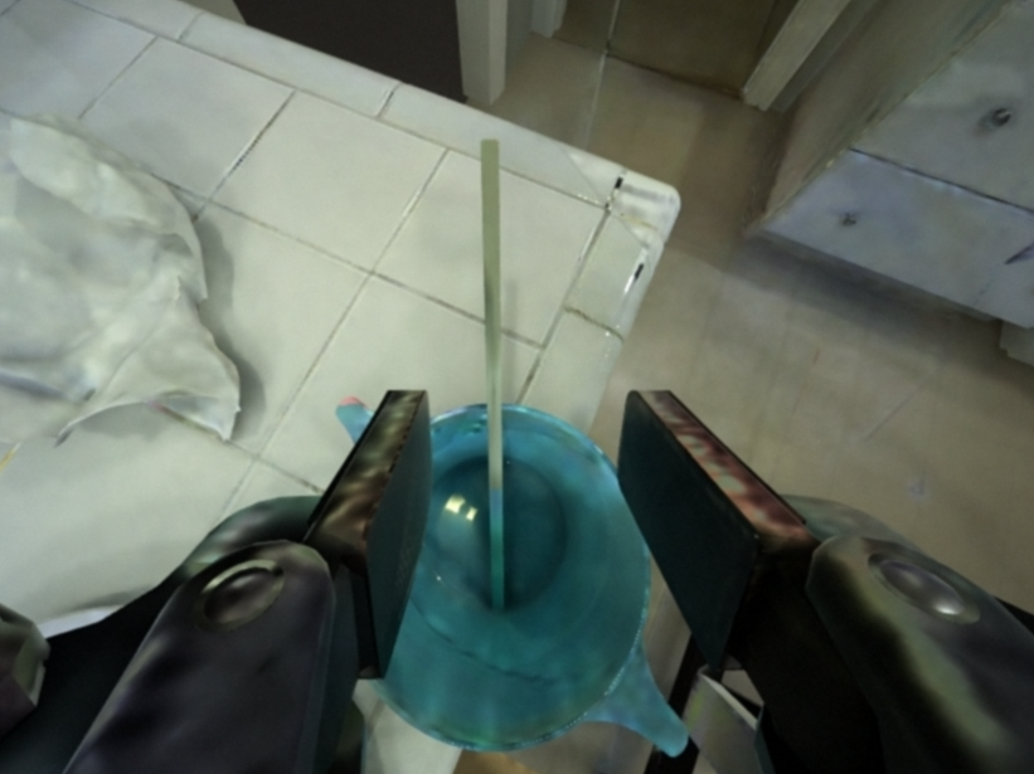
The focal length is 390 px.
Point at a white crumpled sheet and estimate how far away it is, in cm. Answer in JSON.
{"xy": [8, 280], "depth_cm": 17.2}
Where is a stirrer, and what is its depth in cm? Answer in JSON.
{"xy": [494, 305], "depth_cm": 11.7}
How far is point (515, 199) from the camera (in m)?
0.231
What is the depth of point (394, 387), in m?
0.201
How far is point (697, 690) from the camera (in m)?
0.777
